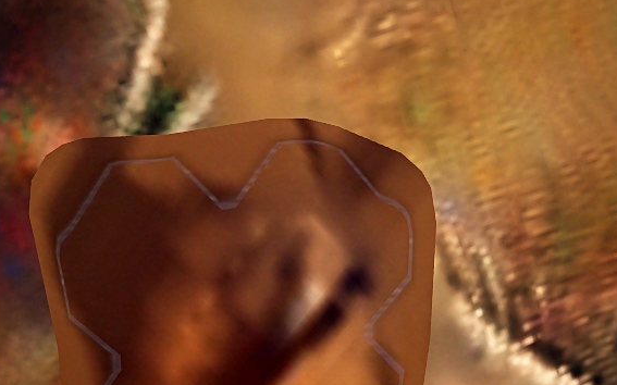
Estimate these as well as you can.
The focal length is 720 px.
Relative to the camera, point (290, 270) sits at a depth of 88mm.
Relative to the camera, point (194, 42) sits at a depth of 206mm.
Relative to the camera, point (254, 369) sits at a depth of 92mm.
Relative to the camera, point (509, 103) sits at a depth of 217mm.
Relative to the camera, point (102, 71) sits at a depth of 201mm.
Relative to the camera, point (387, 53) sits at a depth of 213mm.
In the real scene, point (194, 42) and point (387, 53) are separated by 57mm, point to point.
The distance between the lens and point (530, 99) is 218mm.
